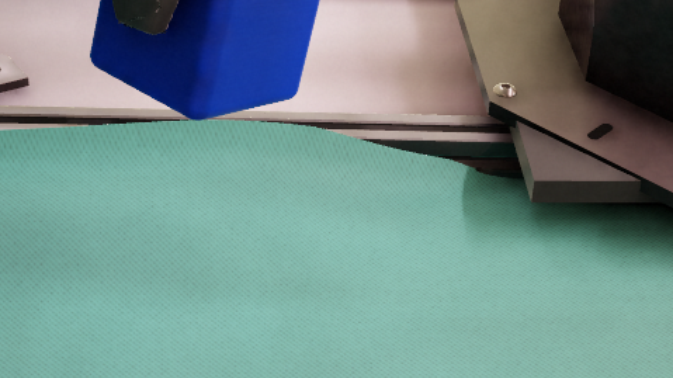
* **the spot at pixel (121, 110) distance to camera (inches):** 26.3
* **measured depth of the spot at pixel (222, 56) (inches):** 16.8
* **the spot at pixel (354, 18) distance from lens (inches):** 30.5
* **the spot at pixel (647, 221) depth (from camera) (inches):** 26.0
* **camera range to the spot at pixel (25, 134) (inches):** 25.1
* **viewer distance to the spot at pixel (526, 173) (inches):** 25.4
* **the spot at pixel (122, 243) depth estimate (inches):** 24.2
